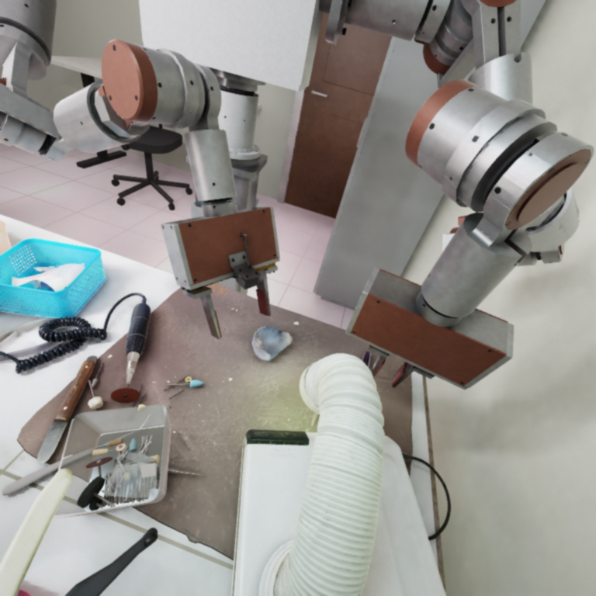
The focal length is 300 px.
distance from camera to the black coiled handpiece cord located at x=83, y=329 (cm): 46.3
the cream dispensing gun located at x=22, y=544 compared to the knife located at x=60, y=424, nearer: cream dispensing gun
closer one (the white dust extractor located at x=365, y=544, the point at x=234, y=341): white dust extractor located at x=365, y=544
